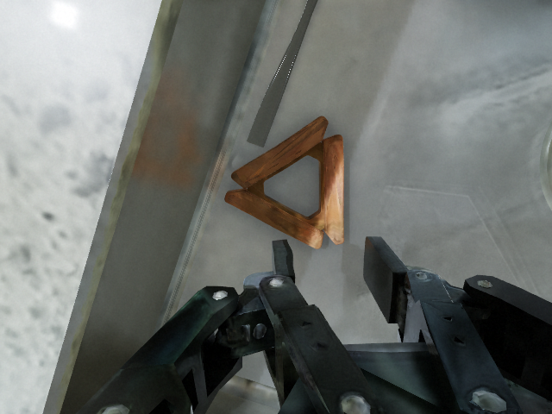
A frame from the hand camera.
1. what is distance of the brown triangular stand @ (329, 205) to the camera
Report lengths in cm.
24.9
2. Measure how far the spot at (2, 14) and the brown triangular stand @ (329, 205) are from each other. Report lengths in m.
0.194
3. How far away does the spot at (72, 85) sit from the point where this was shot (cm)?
9.6
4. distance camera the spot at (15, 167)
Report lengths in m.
0.100
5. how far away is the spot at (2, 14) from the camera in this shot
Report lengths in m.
0.093
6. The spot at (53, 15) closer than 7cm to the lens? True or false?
false
